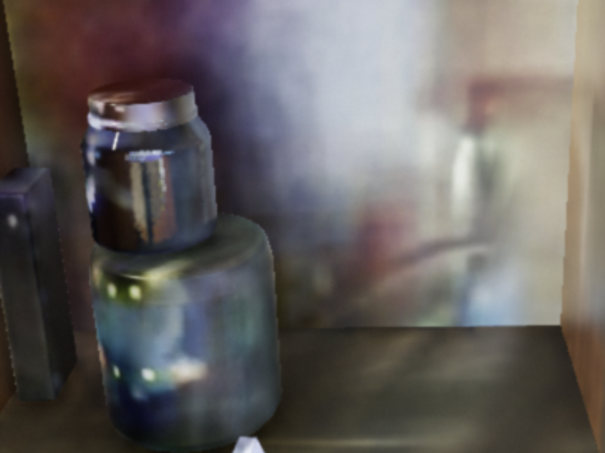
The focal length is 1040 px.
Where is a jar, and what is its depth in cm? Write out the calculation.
Pixel: (141, 214)
Opposite edges: (139, 79), (156, 253)
Span in the image = √((156 − 139)² + (253 − 79)²) = 175 px
True span ≈ 9.2 cm
Depth = focal length × true span / span in the image = 1040 × 9.2 / 175 = 54.7 cm
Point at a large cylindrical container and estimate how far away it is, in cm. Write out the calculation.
Pixel: (171, 388)
Opposite edges: (178, 251), (205, 449)
Span in the image = √((205 − 178)² + (449 − 251)²) = 200 px
True span ≈ 10.4 cm
Depth = focal length × true span / span in the image = 1040 × 10.4 / 200 = 54.1 cm
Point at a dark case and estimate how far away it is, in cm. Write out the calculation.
Pixel: (14, 219)
Opposite edges: (14, 168), (48, 400)
Span in the image = √((48 − 14)² + (400 − 168)²) = 234 px
True span ≈ 13.2 cm
Depth = focal length × true span / span in the image = 1040 × 13.2 / 234 = 58.7 cm
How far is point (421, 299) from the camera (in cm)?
65.9
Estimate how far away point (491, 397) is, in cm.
58.5
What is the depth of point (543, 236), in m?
0.64
